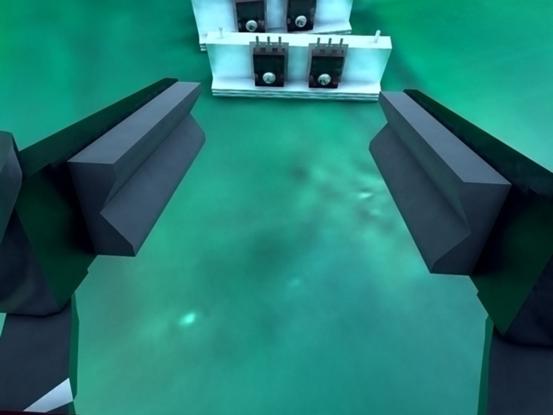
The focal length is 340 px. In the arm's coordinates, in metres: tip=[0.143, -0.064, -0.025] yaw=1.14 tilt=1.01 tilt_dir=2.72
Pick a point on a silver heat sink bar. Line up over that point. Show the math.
Silver heat sink bar: pixel (260, 75)
Going straight down, the gripper lands at: (284, 192)
Error right in the picture ≈ -0.016 m
Error up in the picture ≈ 0.061 m
Picture right, in the arm's axes = (cos(yaw), sin(yaw)) = (cos(1.14), sin(1.14)) = (0.418, 0.909)
Picture up, in the arm's axes = (-sin(yaw), cos(yaw)) = (-0.909, 0.418)
Move = error right * picture right + error up * picture up = -0.016 * (0.418, 0.909) + 0.061 * (-0.909, 0.418) = (-0.062, 0.011) m
Goal = tip + move = (0.143, -0.064) + (-0.062, 0.011) = (0.081, -0.053) m
Length of the move = sqrt((-0.062)^2 + 0.011^2) = 0.063 m
Lined up before the move (within 0.02 m)? 0.063 >= 0.02, so no
